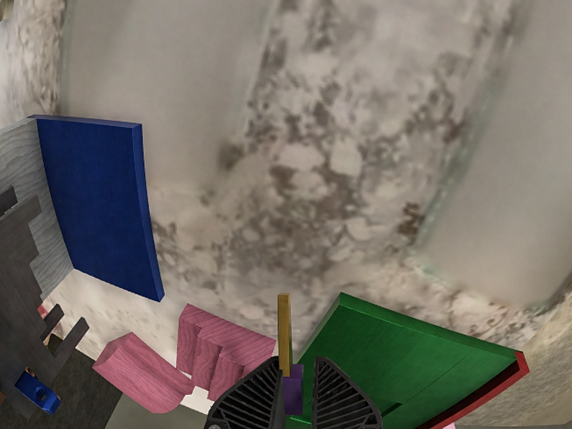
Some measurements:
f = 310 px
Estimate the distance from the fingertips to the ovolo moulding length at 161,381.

220 mm.

